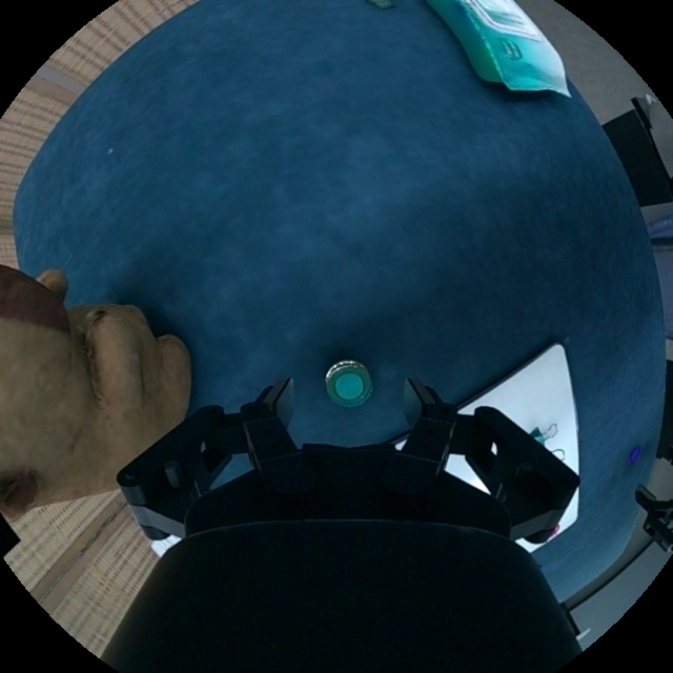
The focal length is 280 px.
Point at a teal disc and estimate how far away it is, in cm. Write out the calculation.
Pixel: (346, 376)
Edge pixels: (325, 384), (371, 384)
Size in pixels = 371 − 325 = 46 px
Real size ≈ 3.0 cm
Depth = focal length × real size / size in pixels = 280 × 3.0 / 46 = 18.3 cm
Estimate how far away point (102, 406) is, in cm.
9.6
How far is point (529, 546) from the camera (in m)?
0.223
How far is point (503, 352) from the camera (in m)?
0.183
